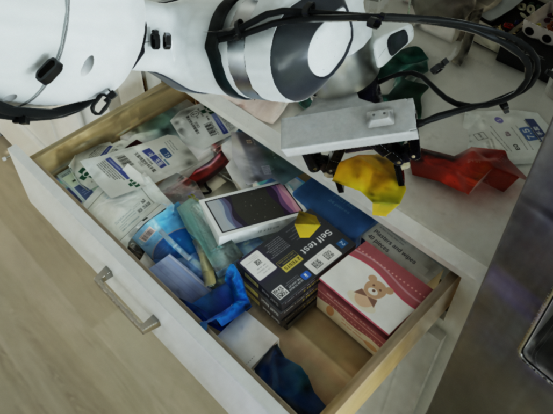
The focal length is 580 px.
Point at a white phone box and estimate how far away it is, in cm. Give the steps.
Location: (237, 223)
Edges: (208, 223), (299, 201)
Span in pixels = √((299 - 208)² + (223 - 201)²) = 94 px
True span ≈ 17.7 cm
Depth = focal length × true span / span in pixels = 580 × 17.7 / 94 = 109.2 cm
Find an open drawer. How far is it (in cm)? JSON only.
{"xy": [45, 194], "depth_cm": 106.4}
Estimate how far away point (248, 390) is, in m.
0.759
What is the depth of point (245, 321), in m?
0.909
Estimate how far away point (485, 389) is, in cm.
76.0
